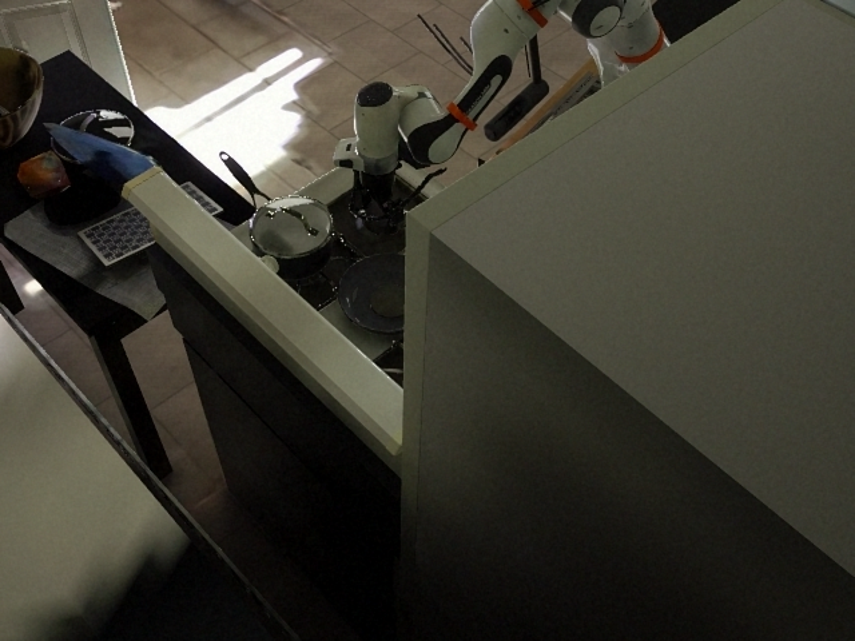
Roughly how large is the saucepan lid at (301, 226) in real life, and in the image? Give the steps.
Real span: about 16.7 cm
Edges: (250, 226), (333, 226)
Span in pixels = 333 - 250 = 83 px
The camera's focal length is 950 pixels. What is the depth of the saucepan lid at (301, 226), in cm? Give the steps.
Distance = focal length * real span / span in pixels = 950 * 16.7 / 83 = 191.1 cm
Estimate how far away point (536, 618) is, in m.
1.360
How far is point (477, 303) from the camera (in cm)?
99.8
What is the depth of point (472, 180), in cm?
104.1
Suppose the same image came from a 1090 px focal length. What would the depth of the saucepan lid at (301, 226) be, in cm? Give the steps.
Distance = focal length * real span / span in pixels = 1090 * 16.7 / 83 = 219.3 cm
